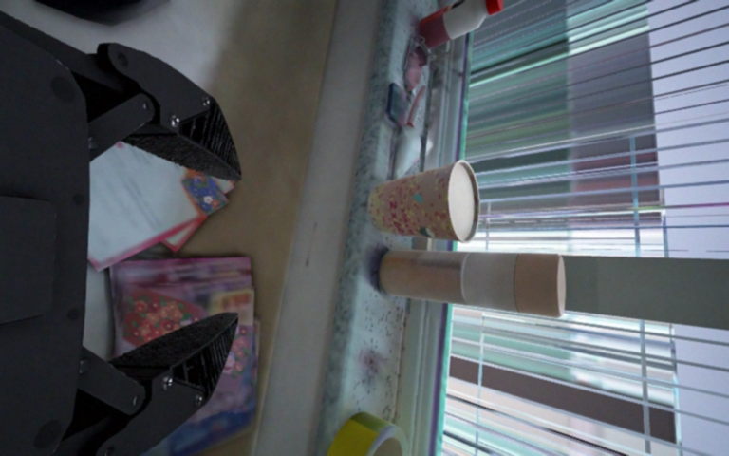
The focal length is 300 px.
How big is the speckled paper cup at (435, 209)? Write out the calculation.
Real span ≈ 13.5 cm
Opposite edges: (374, 228), (479, 197)
Span in the image = √((479 − 374)² + (228 − 197)²) = 109 px
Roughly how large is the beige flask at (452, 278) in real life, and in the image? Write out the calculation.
Real span ≈ 16.1 cm
Opposite edges: (378, 274), (514, 282)
Span in the image = √((514 − 378)² + (282 − 274)²) = 136 px
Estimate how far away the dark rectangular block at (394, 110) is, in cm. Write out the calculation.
Real span ≈ 6.1 cm
Opposite edges: (394, 128), (396, 84)
Span in the image = √((396 − 394)² + (128 − 84)²) = 44 px
Distance from the camera = focal length × real span / span in the image = 300 × 6.1 / 44 = 41.6 cm
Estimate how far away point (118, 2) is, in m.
0.29
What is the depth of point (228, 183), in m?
0.42
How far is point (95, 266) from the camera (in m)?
0.31
